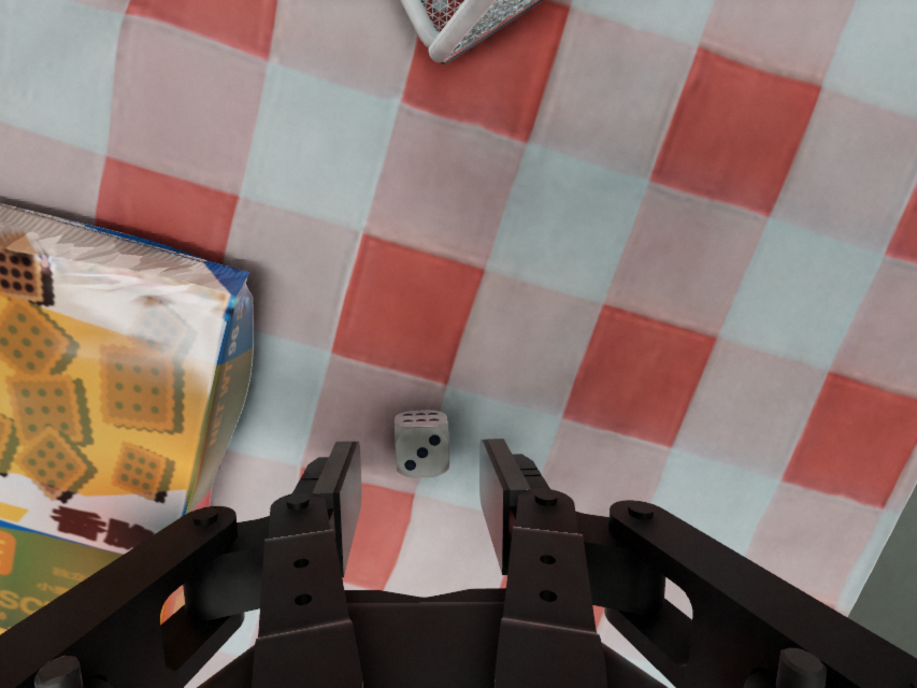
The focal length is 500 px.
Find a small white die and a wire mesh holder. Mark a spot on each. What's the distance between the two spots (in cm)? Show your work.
Small white die: pixel (424, 444), depth ≈ 15.5 cm
Wire mesh holder: pixel (441, 47), depth ≈ 14.1 cm
Offset in the image plane ≈ 11.4 cm
Depth offset = 15.5 − 14.1 = 1.4 cm
Straight-line distance = √(offset in the image plane² + depth offset²) = √(11.4² + 1.4²) = 11.5 cm
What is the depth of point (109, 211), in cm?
15.7
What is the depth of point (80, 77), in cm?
15.0
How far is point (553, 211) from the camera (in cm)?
15.9
